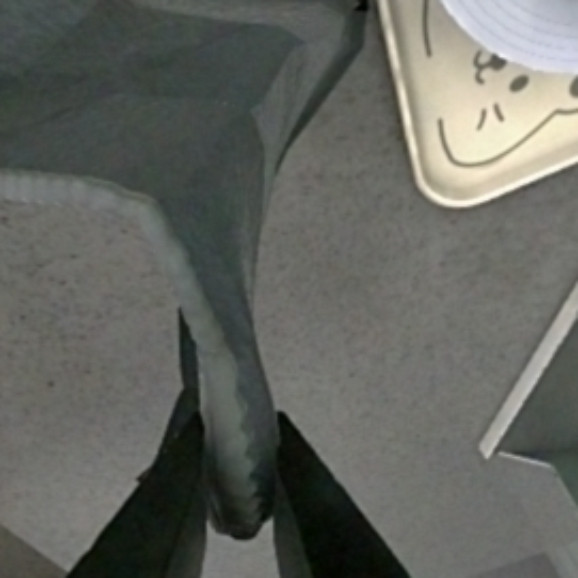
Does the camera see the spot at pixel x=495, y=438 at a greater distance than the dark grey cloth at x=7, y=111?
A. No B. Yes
B
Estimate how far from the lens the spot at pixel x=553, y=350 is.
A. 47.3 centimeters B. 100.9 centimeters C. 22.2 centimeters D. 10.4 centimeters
A
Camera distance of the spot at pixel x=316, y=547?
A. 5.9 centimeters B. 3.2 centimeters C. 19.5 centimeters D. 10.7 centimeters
A
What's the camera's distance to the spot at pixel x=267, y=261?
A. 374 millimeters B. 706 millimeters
A
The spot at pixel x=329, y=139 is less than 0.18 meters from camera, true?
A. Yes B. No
B
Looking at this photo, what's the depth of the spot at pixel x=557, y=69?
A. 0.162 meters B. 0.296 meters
B
